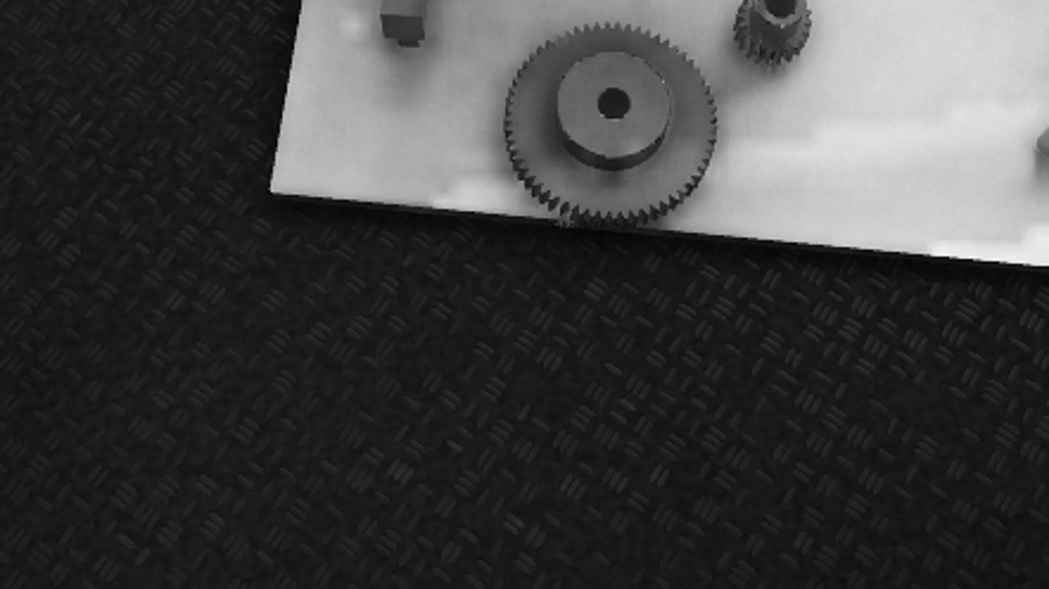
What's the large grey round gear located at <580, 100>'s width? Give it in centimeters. 6.3 centimeters
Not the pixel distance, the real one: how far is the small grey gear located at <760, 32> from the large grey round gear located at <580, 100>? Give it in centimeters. 6.1 centimeters
